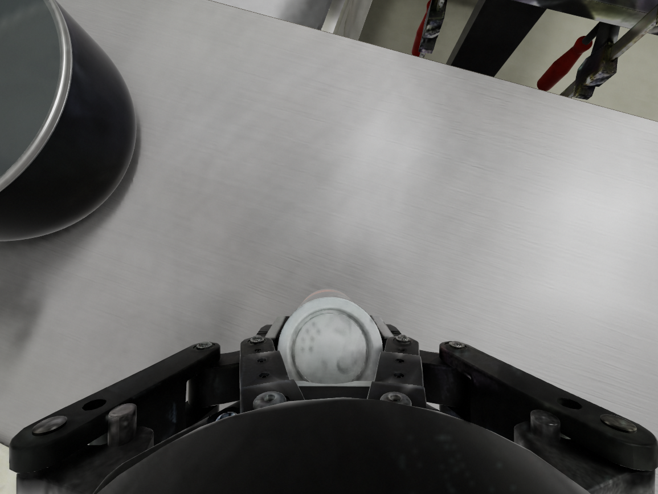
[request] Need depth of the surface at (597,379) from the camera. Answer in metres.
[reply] 0.299 meters
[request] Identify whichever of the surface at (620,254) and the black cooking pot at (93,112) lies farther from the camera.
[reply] the surface at (620,254)
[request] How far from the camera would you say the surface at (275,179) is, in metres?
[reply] 0.324 meters
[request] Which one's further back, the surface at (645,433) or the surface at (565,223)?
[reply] the surface at (565,223)
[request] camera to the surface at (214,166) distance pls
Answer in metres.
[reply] 0.326 meters
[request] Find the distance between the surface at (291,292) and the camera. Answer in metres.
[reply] 0.310 meters
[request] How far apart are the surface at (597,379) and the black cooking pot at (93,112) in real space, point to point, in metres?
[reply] 0.533 meters
